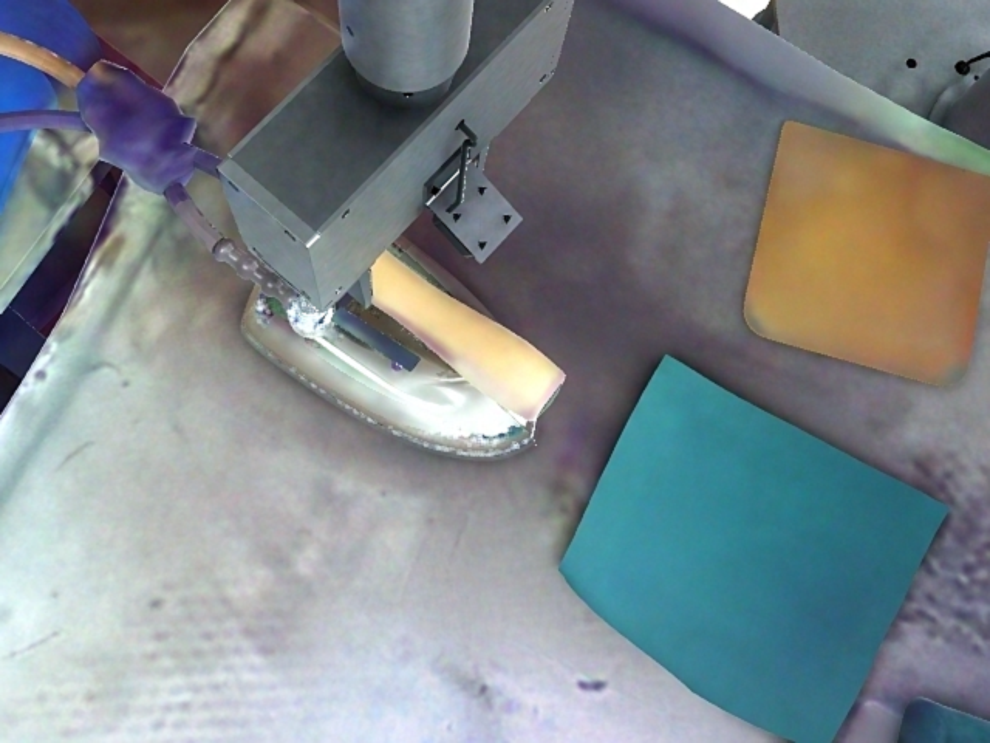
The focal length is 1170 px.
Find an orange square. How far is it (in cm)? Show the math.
Pixel: (901, 259)
Edges: (761, 225), (981, 285)
Apparent size = sqrt((981 - 761)^2 + (285 - 225)^2) = 228 px
True size ≈ 15.4 cm
Depth = focal length * true size / apparent size = 1170 * 15.4 / 228 = 79.0 cm
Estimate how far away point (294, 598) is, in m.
0.706
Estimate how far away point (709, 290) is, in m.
0.773
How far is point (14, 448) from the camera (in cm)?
71.4
